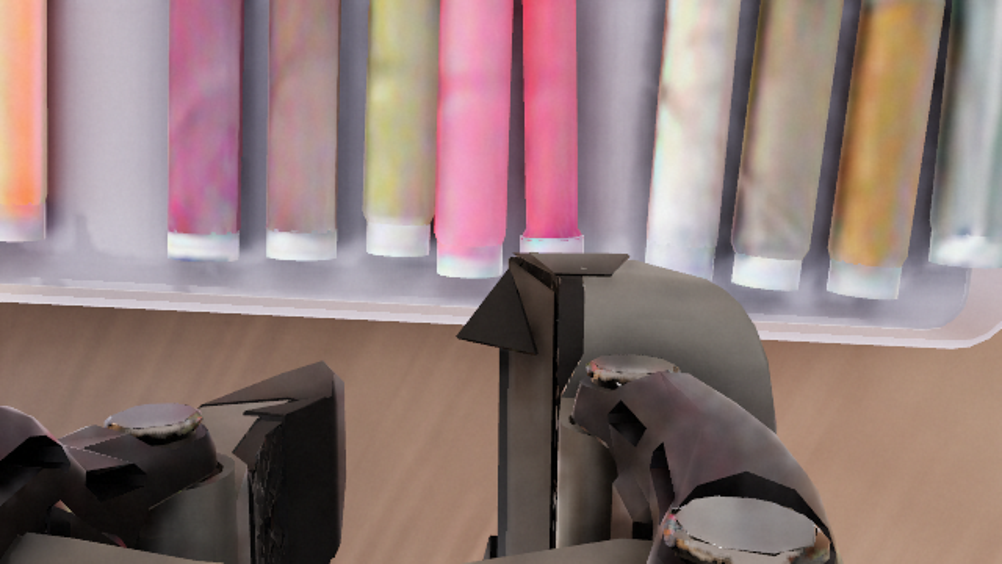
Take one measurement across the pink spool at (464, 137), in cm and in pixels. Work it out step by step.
Actual size ≈ 1.3 cm
Endpoints: (437, 137), (508, 139)
Size in pixels = √((508 - 437)² + (139 - 137)²) = 71 px
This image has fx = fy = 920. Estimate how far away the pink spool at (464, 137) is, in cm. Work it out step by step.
Distance = focal length · actual size / size in pixels = 920 · 1.3 / 71 = 16.8 cm
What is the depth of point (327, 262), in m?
0.18
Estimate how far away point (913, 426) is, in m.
0.22
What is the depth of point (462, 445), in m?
0.22
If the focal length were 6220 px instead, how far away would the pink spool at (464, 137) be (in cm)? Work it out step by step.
Distance = focal length · actual size / size in pixels = 6220 · 1.3 / 71 = 113.9 cm
